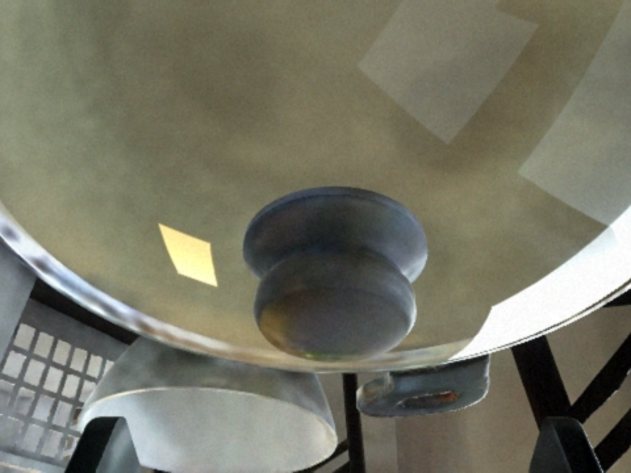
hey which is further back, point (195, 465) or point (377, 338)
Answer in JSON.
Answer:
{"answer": "point (195, 465)"}
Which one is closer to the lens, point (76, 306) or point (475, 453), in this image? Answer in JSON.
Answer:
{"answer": "point (76, 306)"}
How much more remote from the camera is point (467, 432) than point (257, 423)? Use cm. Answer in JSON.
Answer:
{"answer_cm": 63.0}
